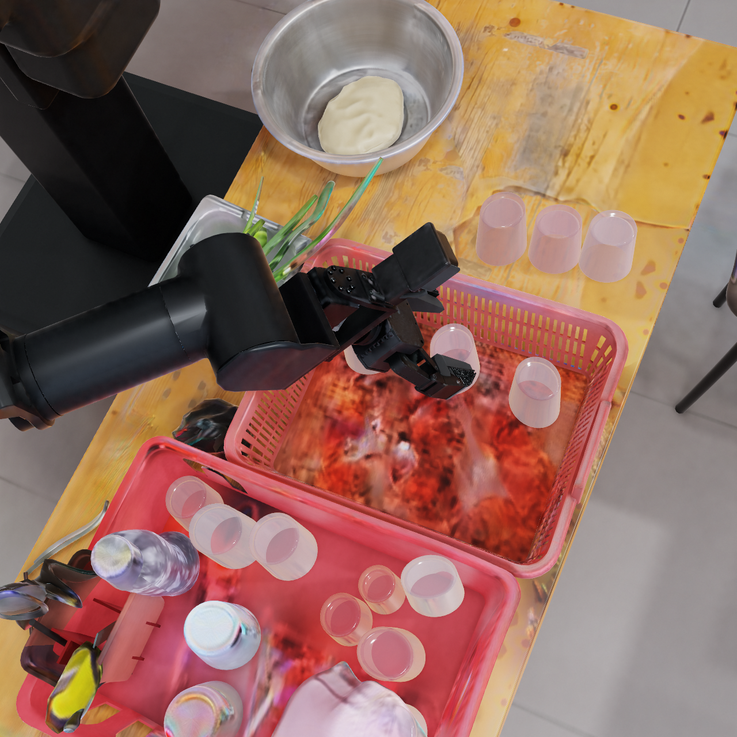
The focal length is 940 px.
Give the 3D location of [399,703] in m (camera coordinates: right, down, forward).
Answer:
(0.030, 0.323, 0.902)

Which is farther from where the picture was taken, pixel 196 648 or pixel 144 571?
pixel 196 648

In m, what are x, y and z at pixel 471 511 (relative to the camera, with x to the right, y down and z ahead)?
(0.121, 0.167, 1.100)

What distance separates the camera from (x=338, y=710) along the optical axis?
0.901 m

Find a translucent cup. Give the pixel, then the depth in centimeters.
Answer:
(356, 616), 98.7 centimeters

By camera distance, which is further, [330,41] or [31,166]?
[31,166]

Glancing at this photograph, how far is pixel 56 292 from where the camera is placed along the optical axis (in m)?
1.680

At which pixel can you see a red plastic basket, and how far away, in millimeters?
(453,492), 1110 millimeters

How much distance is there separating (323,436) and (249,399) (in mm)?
126

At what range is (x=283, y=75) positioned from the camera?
1281 mm

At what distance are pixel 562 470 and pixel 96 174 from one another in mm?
825

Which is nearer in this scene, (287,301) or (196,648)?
(287,301)

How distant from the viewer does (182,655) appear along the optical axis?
107.7 cm

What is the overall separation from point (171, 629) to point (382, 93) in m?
0.748

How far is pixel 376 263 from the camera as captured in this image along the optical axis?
3.700 feet

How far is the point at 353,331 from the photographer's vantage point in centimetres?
91.0

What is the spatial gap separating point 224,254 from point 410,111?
24.37 inches

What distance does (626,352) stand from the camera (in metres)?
1.037

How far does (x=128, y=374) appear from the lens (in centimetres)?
77.2
